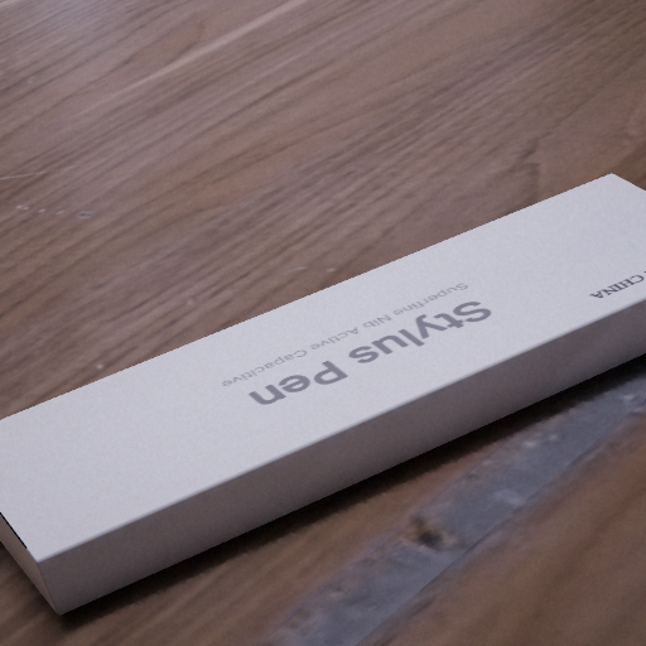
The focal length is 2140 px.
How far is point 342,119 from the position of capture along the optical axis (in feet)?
2.163

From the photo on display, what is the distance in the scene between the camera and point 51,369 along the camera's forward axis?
552 millimetres

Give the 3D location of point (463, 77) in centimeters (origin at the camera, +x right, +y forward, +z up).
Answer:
(4.4, 67.3, 7.7)

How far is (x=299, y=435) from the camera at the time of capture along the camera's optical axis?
47.6 centimetres

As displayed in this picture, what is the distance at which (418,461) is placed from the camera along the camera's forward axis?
0.490 metres

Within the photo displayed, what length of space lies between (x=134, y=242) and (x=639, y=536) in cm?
20.7

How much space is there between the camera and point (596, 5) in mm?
708

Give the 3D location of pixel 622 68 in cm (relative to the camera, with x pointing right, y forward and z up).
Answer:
(9.2, 66.1, 7.8)

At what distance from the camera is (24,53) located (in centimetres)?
74.6

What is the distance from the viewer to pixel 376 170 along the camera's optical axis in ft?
2.048

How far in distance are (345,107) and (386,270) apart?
5.53 inches

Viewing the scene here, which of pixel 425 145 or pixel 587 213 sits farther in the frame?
pixel 425 145

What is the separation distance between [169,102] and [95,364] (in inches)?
6.37

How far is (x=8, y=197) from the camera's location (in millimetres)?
646

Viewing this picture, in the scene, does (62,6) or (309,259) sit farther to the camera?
(62,6)

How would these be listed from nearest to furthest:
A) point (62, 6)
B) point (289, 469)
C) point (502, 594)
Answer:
point (502, 594) → point (289, 469) → point (62, 6)

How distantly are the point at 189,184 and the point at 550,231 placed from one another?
0.136m
